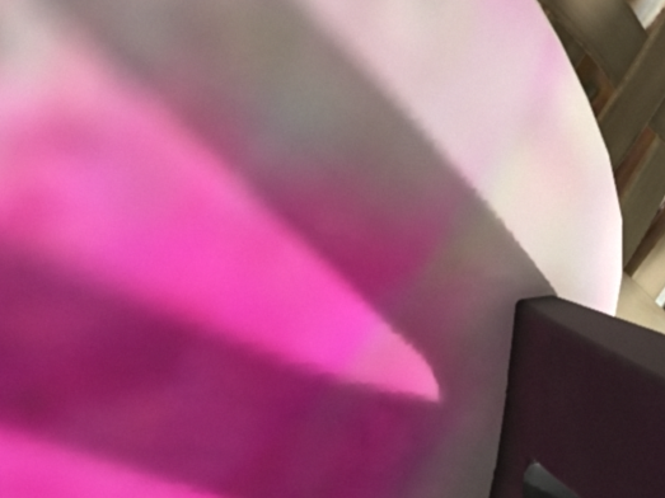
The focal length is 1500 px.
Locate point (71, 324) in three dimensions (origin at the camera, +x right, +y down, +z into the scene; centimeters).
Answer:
(-1.7, 0.5, 9.7)

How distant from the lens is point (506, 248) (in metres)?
0.101

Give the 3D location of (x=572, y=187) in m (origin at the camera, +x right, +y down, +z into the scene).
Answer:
(0.016, -0.004, 0.104)

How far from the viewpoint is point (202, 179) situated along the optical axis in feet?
0.305

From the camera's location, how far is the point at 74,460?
10.2 cm

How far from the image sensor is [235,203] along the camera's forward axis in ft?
0.308

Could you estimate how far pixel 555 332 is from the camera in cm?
9.4

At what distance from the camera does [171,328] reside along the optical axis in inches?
3.85

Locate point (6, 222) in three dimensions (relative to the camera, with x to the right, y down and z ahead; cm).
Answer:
(-2.1, -0.2, 9.3)

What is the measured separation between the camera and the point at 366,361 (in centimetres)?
10.1

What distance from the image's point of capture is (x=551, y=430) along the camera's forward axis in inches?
3.74

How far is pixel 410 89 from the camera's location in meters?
0.095
